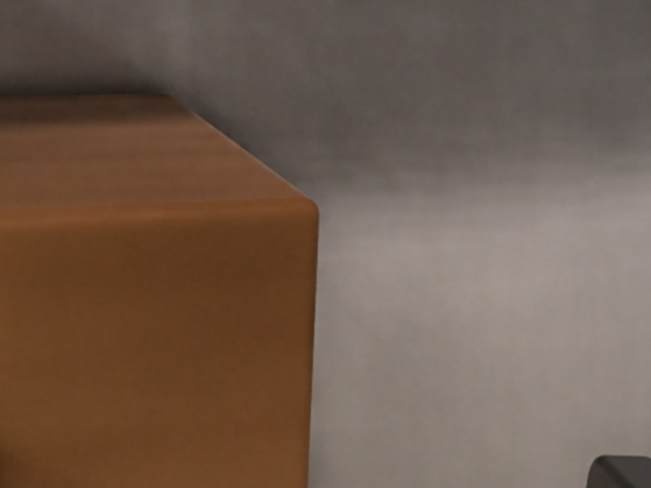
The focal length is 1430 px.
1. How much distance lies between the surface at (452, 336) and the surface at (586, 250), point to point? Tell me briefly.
Close to 2.0 cm.
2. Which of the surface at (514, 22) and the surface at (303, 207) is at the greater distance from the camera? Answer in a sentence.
My answer is the surface at (514, 22).
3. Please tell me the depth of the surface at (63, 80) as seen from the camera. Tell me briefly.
About 15.1 cm from the camera.
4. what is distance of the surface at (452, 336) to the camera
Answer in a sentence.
That's 17.5 cm.
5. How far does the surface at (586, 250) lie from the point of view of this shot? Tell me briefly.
17.8 cm from the camera.
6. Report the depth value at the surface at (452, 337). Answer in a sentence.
Its depth is about 17.6 cm.
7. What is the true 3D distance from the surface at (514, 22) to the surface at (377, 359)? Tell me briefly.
Somewhere around 4.3 cm.
